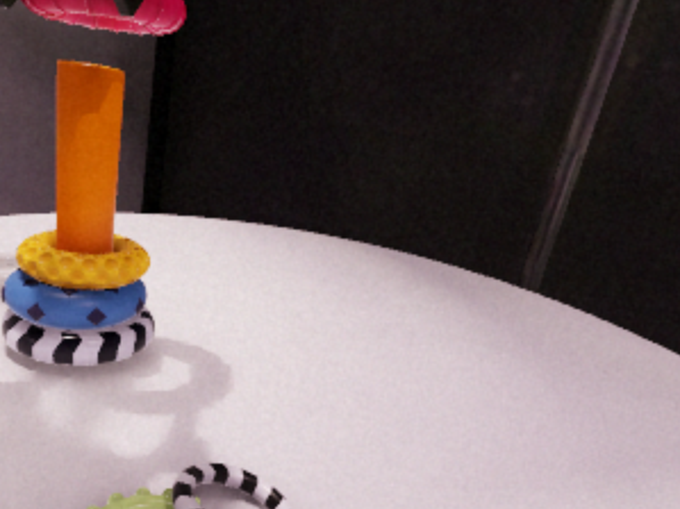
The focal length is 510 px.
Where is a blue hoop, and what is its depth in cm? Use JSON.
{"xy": [80, 314], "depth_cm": 32.8}
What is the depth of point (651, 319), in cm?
104.8
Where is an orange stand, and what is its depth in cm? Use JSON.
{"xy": [87, 230], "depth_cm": 34.0}
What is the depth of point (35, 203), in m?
1.817
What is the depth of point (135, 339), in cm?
35.7
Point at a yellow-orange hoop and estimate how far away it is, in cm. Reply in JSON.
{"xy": [39, 246], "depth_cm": 33.4}
